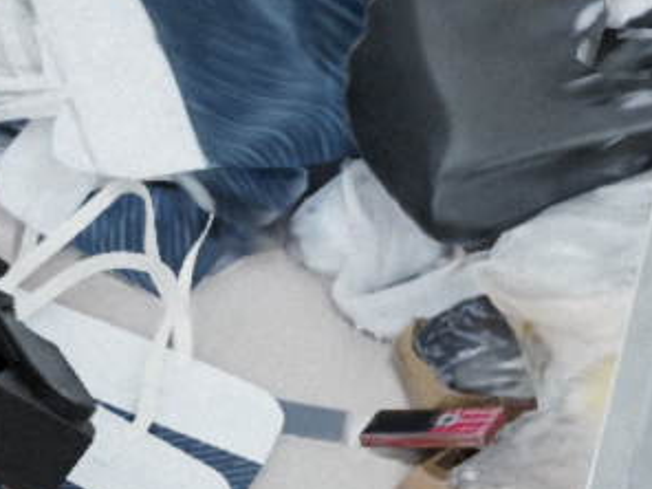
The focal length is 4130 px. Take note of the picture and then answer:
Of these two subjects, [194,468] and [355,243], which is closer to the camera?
[194,468]

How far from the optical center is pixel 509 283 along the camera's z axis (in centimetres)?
425.3

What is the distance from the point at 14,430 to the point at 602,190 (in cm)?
89.4

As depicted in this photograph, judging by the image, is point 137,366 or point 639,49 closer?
point 137,366

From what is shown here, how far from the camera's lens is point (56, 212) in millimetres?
4413

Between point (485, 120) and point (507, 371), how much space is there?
0.944 ft

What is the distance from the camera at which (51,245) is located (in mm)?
4343

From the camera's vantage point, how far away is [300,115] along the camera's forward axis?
4468 millimetres

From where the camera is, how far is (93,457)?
4128 millimetres

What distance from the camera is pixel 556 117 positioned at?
4377mm

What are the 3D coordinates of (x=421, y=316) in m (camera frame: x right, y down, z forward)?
(0.101, 0.076, 4.377)

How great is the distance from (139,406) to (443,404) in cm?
32.2

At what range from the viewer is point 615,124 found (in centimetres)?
435.4

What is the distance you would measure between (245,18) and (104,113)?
225 millimetres

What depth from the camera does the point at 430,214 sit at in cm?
428.1

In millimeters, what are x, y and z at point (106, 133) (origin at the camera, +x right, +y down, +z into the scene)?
(-235, -119, 4430)
